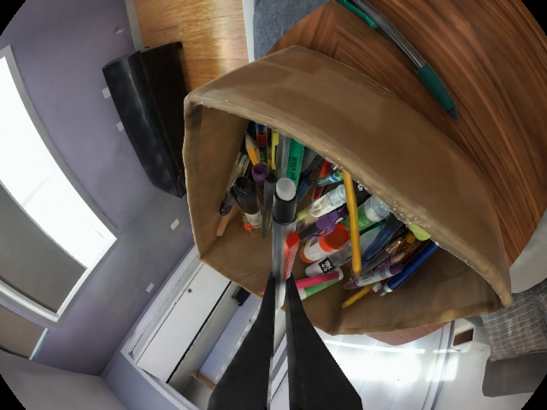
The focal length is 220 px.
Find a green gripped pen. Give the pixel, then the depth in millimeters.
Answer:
[377, 19], 90 millimeters

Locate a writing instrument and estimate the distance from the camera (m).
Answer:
[280, 234], 0.074 m

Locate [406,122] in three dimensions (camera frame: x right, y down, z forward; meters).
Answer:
(0.074, -0.046, 0.102)

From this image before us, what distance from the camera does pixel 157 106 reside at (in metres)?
1.190

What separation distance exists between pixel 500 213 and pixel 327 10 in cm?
22.5

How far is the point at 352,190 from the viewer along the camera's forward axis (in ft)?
0.502

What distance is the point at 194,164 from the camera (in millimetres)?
118

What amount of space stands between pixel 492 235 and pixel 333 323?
0.233 metres

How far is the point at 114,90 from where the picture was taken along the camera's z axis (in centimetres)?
109.4

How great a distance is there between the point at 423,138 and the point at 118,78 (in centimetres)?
158.6

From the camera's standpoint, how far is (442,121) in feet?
0.395

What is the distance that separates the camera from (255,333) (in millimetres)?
82

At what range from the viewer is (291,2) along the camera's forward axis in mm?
420

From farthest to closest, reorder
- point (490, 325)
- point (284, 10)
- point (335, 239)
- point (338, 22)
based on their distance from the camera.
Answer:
point (490, 325) → point (284, 10) → point (335, 239) → point (338, 22)

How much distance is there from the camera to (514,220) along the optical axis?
121 millimetres

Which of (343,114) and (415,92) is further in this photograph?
(415,92)

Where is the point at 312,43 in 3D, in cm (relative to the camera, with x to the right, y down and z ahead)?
(2.8, -11.7, 13.0)

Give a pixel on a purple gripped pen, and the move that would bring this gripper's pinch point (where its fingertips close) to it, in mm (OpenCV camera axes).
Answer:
(329, 222), offset (41, -26, 57)

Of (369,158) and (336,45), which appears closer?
(369,158)

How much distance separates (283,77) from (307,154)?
0.084 metres
